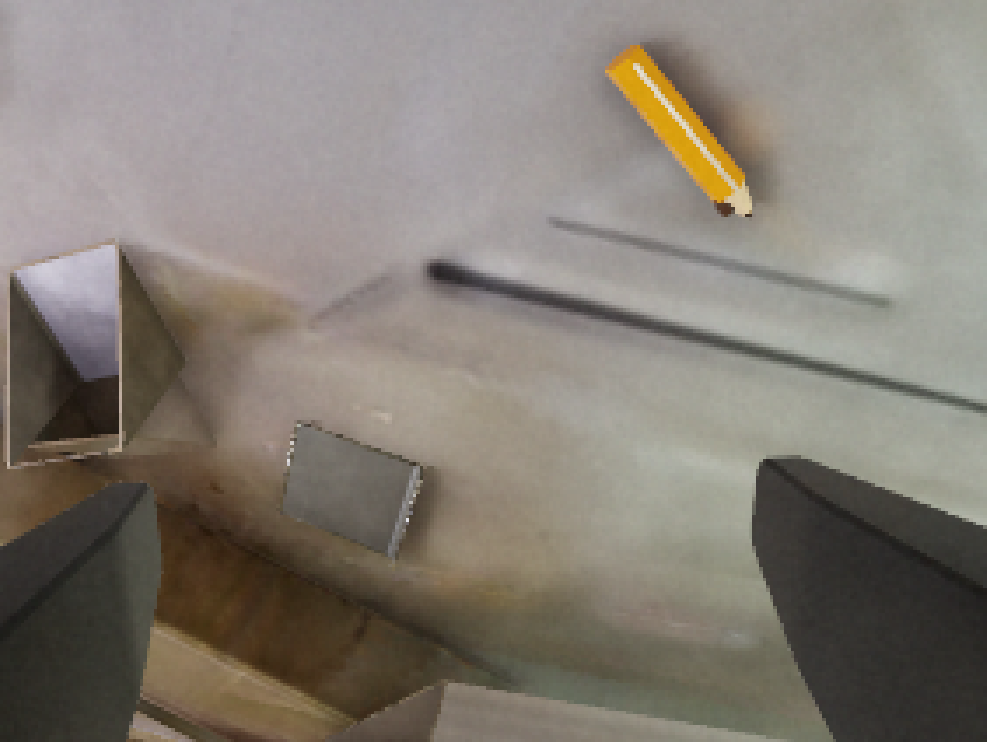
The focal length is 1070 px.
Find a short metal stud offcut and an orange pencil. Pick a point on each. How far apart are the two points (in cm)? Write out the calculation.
Short metal stud offcut: at (75, 295), depth ≈ 34.5 cm
Orange pencil: at (638, 64), depth ≈ 24.6 cm
Offset in the image plane ≈ 16.7 cm
Depth offset = 34.5 - 24.6 = 9.9 cm
Distance = sqrt(offset in the image plane^2 + depth offset^2) = sqrt(16.7^2 + 9.9^2) = 19.4 cm
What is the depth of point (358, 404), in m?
0.34
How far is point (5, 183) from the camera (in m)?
0.33
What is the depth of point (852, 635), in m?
0.09
